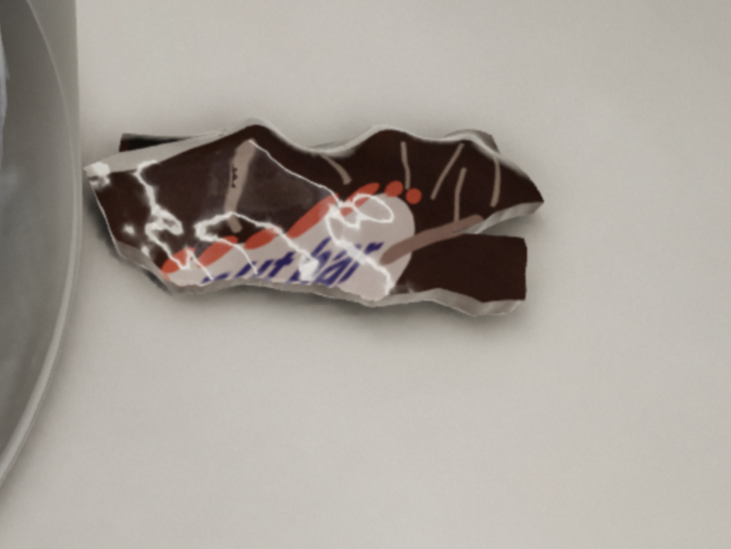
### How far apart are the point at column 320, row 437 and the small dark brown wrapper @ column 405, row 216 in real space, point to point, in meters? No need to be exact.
About 0.04 metres, straight-line.

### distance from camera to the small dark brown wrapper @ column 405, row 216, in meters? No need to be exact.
Approximately 0.35 metres.

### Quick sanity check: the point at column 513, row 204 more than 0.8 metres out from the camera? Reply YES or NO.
NO.

